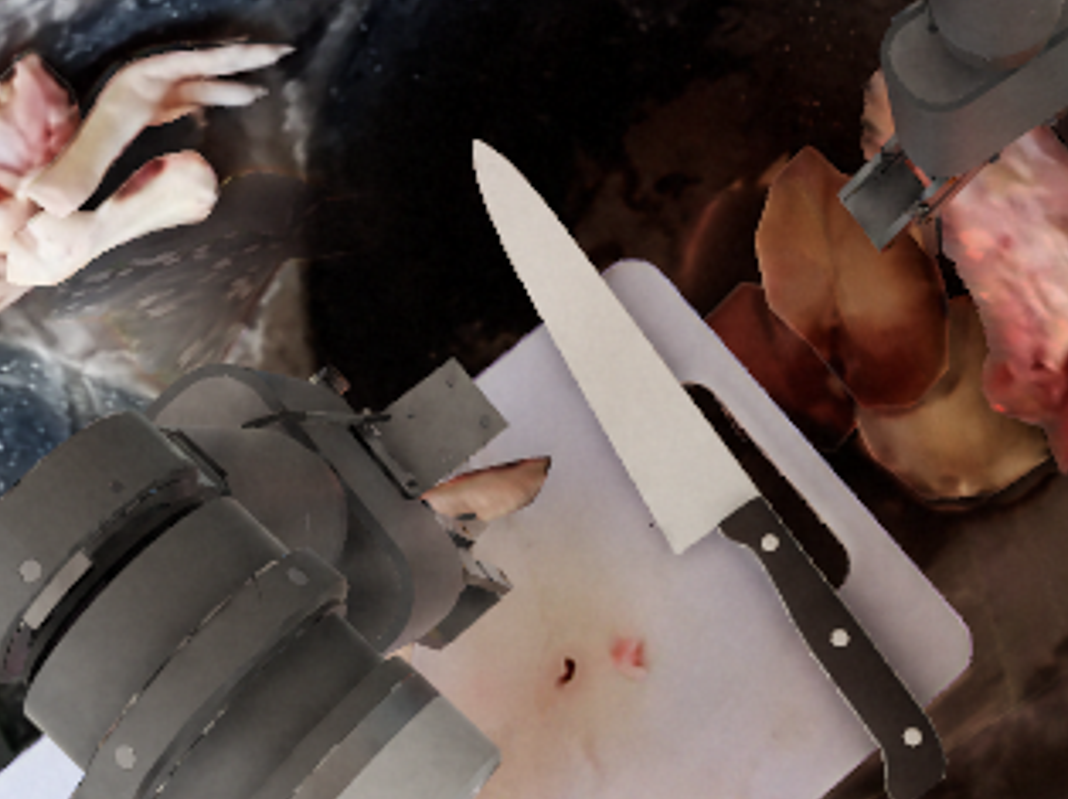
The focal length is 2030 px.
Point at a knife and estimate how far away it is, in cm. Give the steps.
Pixel: (593, 324)
Edge pixels: (647, 506), (727, 446)
Span in the image = sqrt((727 - 647)^2 + (506 - 446)^2) = 100 px
Actual span: about 3.9 cm
Depth = focal length * actual span / span in the image = 2030 * 3.9 / 100 = 79.2 cm
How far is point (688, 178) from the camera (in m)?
1.005
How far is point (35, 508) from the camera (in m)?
0.376
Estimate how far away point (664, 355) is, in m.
0.803
